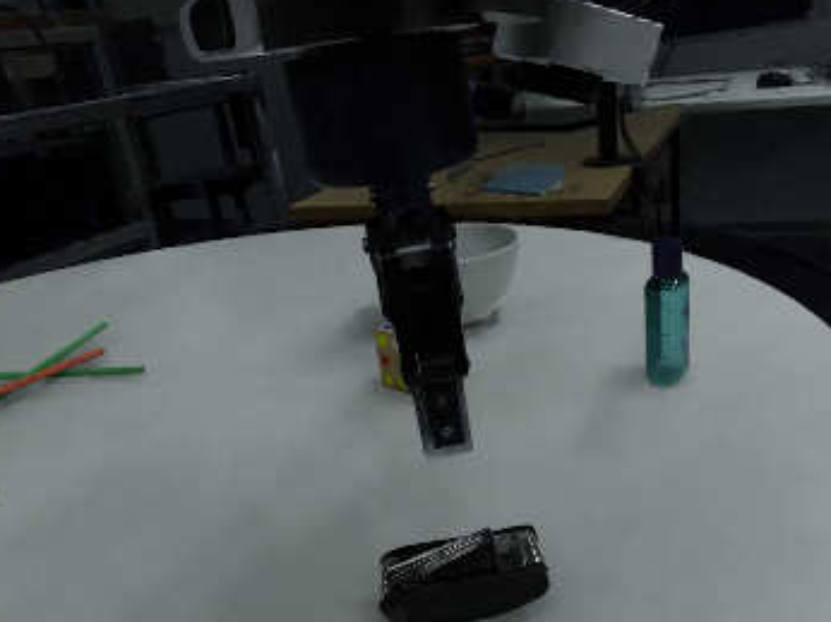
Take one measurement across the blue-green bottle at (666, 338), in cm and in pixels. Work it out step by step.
Physical size ≈ 8.6 cm
Endpoints: (666, 279), (666, 386)
Size in the image = 386 - 279 = 107 px
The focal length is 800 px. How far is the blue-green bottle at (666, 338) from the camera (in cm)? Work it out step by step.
Depth = focal length × physical size / size in the image = 800 × 8.6 / 107 = 64.3 cm
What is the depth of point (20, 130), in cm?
182.6
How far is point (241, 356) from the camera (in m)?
0.795
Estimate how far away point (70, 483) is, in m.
0.590
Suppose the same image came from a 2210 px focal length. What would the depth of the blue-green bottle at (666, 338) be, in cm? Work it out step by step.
Depth = focal length × physical size / size in the image = 2210 × 8.6 / 107 = 177.6 cm
